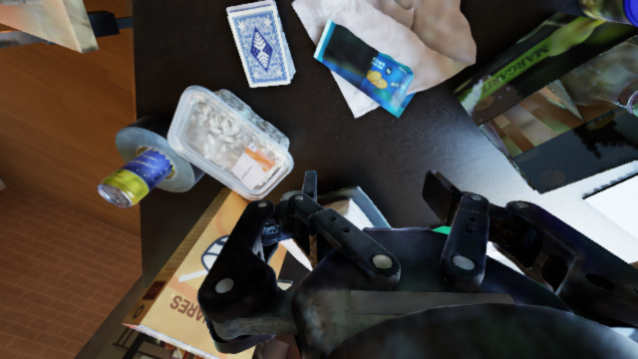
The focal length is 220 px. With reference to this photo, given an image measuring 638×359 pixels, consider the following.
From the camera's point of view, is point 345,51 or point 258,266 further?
point 345,51

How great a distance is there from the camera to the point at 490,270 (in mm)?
76

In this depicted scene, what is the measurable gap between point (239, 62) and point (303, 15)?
0.115 metres

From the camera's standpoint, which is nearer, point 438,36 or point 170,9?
point 438,36

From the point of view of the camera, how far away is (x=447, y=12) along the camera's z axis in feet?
0.794

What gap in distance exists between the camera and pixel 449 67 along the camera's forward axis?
25.9 centimetres

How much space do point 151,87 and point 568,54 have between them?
53.7 centimetres

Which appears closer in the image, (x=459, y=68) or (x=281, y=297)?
(x=281, y=297)

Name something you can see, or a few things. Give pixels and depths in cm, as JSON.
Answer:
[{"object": "snack bar", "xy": [364, 69], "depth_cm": 28.7}, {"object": "clear snack container", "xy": [240, 147], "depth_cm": 34.5}, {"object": "dark bottle carrier", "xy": [560, 143], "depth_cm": 20.3}]

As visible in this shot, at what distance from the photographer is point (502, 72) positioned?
0.777 ft

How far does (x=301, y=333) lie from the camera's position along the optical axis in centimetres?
6.2

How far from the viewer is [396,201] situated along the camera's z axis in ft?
1.453

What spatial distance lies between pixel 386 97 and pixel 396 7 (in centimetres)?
9.7

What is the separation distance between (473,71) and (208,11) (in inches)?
13.73

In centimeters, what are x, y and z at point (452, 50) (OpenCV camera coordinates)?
(16.1, -15.6, 27.0)

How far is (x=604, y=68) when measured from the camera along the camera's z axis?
0.172m

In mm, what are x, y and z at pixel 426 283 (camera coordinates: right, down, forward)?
(34, 33, 71)

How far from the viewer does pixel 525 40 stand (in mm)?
243
